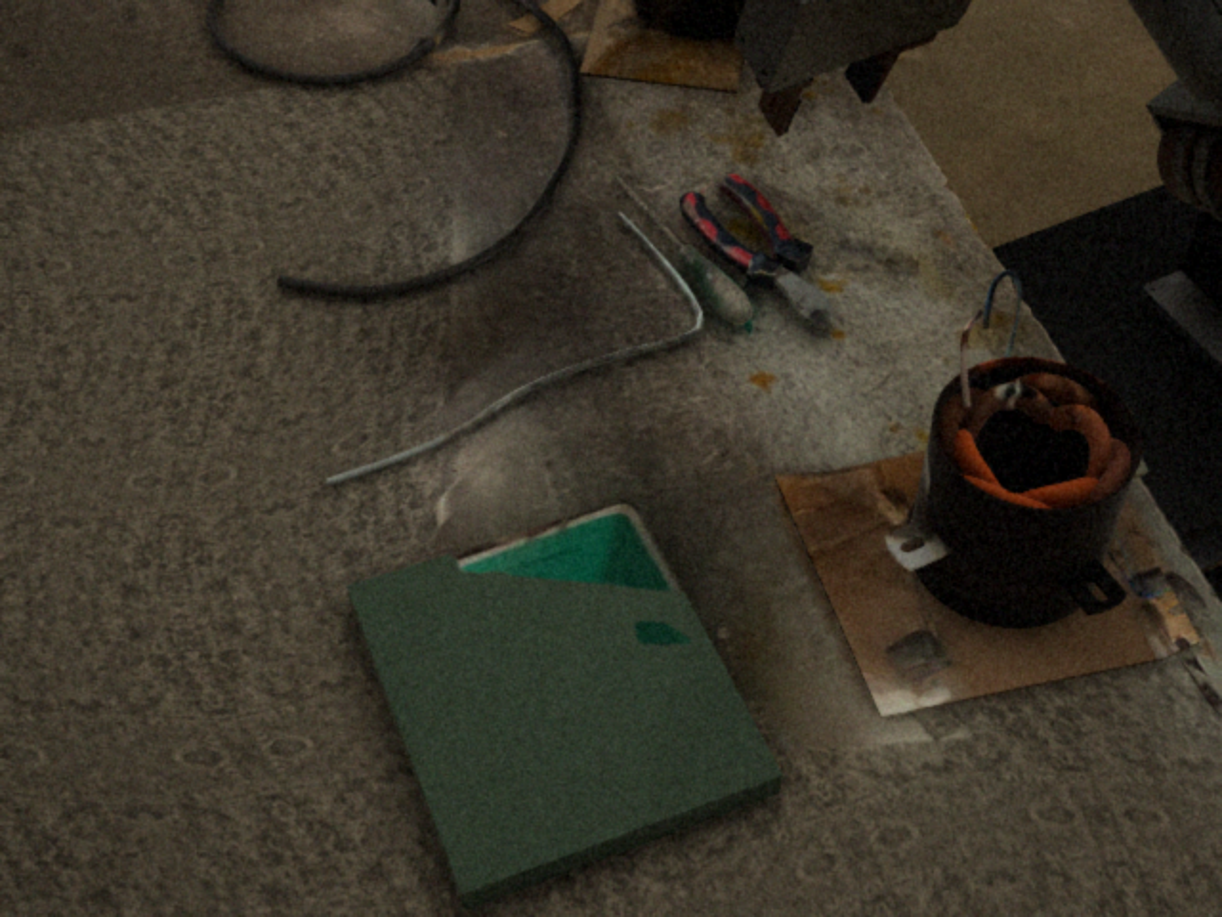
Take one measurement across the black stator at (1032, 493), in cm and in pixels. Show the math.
Actual span ≈ 16.7 cm
Edge pixels: (983, 623), (1080, 368)
Apparent span = √((1080 - 983)² + (623 - 368)²) = 273 px
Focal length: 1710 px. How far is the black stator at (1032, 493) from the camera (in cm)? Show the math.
Depth = focal length × actual span / apparent span = 1710 × 16.7 / 273 = 104.6 cm
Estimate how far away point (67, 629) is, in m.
1.060
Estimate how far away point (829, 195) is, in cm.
132.5
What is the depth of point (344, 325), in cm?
123.4
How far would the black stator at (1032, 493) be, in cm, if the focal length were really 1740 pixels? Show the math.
Depth = focal length × actual span / apparent span = 1740 × 16.7 / 273 = 106.4 cm
